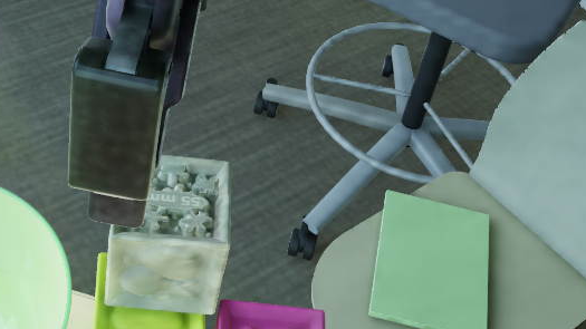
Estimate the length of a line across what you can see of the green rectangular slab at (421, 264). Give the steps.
True span: about 17.3 cm
Edges: (376, 258), (487, 274)
Span in the image = sqrt((487 - 376)^2 + (274 - 258)^2) = 112 px
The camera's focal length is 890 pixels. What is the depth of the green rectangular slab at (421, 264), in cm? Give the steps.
Distance = focal length * true span / span in the image = 890 * 17.3 / 112 = 137.5 cm
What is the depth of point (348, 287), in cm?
131.1
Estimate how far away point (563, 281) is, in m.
1.384
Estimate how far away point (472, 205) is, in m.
1.471
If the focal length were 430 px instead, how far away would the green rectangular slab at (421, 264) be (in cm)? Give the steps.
Distance = focal length * true span / span in the image = 430 * 17.3 / 112 = 66.4 cm
